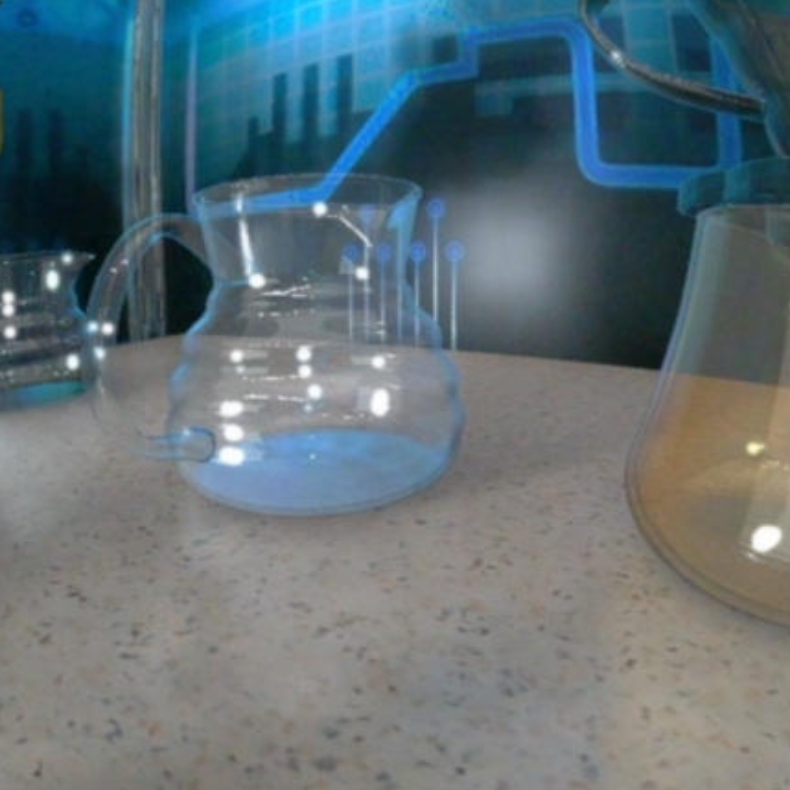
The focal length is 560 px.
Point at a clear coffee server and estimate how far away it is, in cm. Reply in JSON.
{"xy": [301, 393], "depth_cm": 14.8}
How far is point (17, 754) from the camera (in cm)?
7.0
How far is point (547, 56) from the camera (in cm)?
38.6
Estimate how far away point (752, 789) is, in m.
0.061
